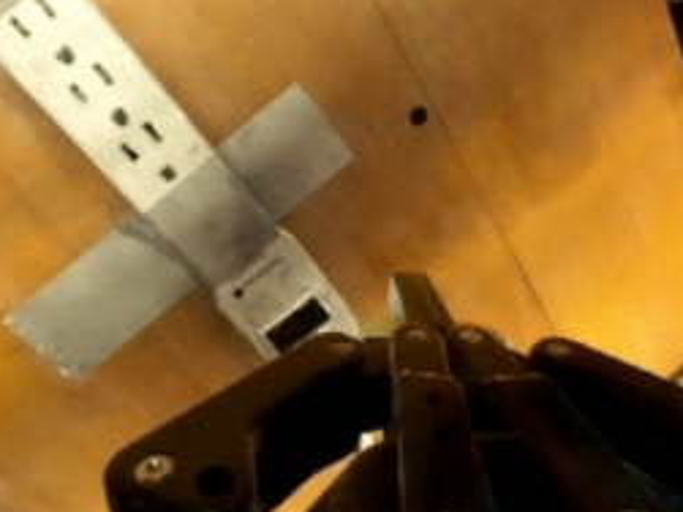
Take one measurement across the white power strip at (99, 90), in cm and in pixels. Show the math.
Actual span ~ 4.1 cm
Edges: (59, 125), (138, 59)
Span in the image = sqrt((138 - 59)**2 + (125 - 59)**2) = 103 px
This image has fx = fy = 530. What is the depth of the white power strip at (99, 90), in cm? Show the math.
Distance = focal length * actual span / span in the image = 530 * 4.1 / 103 = 21.1 cm
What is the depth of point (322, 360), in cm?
10.8
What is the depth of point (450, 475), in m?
0.076
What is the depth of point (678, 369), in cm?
38.8
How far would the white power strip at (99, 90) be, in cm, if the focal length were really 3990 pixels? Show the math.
Distance = focal length * actual span / span in the image = 3990 * 4.1 / 103 = 158.8 cm
